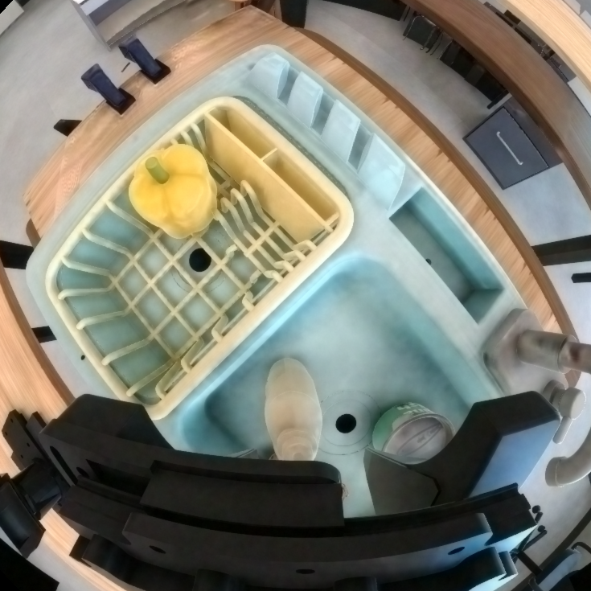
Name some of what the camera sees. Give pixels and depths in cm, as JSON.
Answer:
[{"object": "yellow dish rack", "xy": [304, 213], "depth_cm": 16.0}, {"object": "toy kitchen", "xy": [156, 8], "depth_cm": 87.8}, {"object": "white bottle", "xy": [291, 424], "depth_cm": 13.1}, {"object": "yellow bell pepper", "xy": [181, 184], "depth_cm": 13.4}, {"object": "blue clamp", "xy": [128, 49], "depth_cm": 19.3}]

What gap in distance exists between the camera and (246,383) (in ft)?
0.700

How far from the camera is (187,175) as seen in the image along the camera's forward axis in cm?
13.6

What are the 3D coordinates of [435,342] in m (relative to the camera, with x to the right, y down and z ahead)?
(0.099, 0.034, 0.185)

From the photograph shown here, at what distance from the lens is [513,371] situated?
0.503ft

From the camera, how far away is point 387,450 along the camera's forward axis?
18.9cm

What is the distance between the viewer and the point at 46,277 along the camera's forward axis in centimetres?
14.6

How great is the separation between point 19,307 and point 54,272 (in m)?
0.240

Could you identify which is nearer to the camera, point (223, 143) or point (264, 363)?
point (223, 143)

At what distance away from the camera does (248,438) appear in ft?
0.700

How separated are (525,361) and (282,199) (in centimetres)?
19.3

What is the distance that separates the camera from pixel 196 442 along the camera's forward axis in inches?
6.66

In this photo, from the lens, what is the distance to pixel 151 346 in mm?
207

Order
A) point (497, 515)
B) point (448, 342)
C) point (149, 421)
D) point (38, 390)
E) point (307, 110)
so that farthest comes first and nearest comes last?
point (38, 390)
point (448, 342)
point (307, 110)
point (149, 421)
point (497, 515)

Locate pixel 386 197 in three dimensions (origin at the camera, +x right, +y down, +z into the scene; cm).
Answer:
(5.3, -5.7, 15.6)

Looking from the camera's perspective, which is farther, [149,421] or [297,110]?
[297,110]

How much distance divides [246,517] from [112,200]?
18.9 centimetres

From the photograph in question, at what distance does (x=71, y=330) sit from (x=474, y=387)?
28.6 cm
